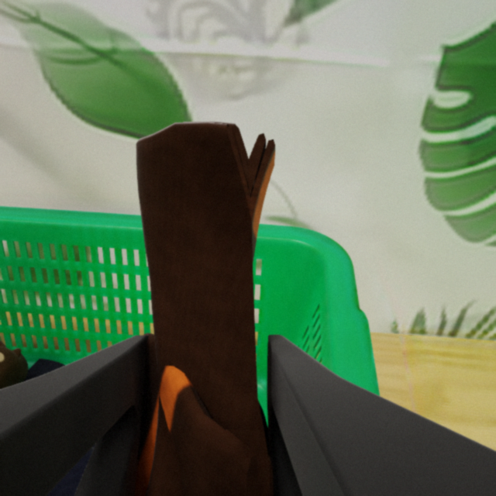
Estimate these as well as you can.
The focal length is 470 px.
Along the tool's pointing axis, how far past the tip is the green plastic basket at (87, 223), in inches?
=> 7.6 inches
Does the green plastic basket at (87, 223) appear on the right-hand side relative to the gripper?
=> no
